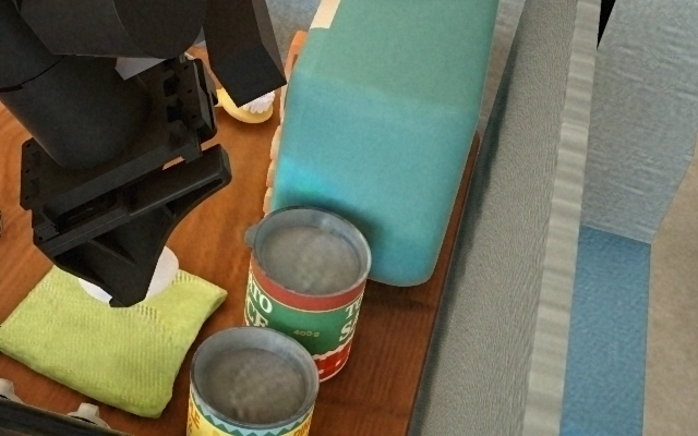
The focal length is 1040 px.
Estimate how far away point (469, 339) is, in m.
0.44
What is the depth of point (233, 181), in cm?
73.6
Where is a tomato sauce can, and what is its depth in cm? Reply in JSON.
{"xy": [288, 285], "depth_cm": 57.4}
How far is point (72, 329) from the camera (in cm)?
61.3
